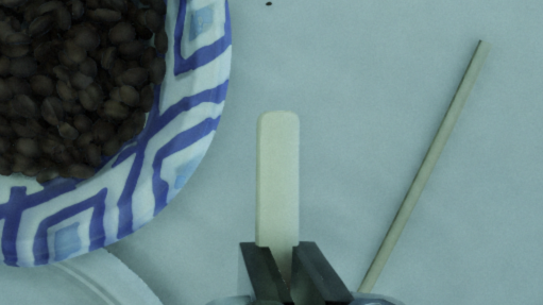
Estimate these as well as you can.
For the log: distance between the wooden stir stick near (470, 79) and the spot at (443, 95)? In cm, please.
1.1 cm
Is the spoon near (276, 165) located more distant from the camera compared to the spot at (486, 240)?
nope
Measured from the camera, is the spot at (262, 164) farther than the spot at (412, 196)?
nope
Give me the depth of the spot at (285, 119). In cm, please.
15.7 cm
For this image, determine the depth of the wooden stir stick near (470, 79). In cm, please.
26.6 cm
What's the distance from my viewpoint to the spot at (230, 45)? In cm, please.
21.1 cm
